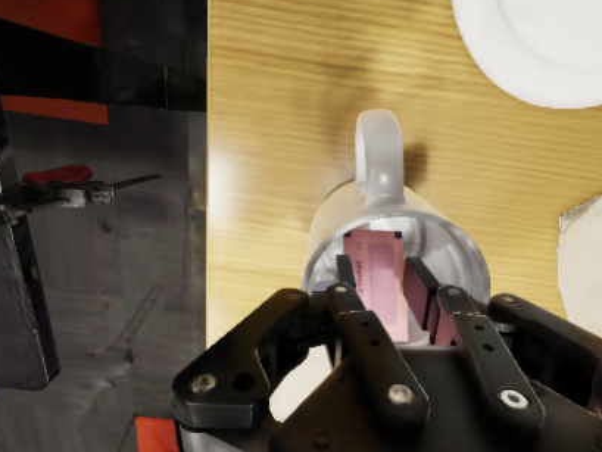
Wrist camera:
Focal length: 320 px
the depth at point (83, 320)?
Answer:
Roughly 1267 millimetres.
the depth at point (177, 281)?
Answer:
Roughly 1187 millimetres.
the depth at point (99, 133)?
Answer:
Roughly 1044 millimetres.
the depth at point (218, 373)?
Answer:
Roughly 80 millimetres.
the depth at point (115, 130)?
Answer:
Roughly 1037 millimetres.
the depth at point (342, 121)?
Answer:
Roughly 228 millimetres.
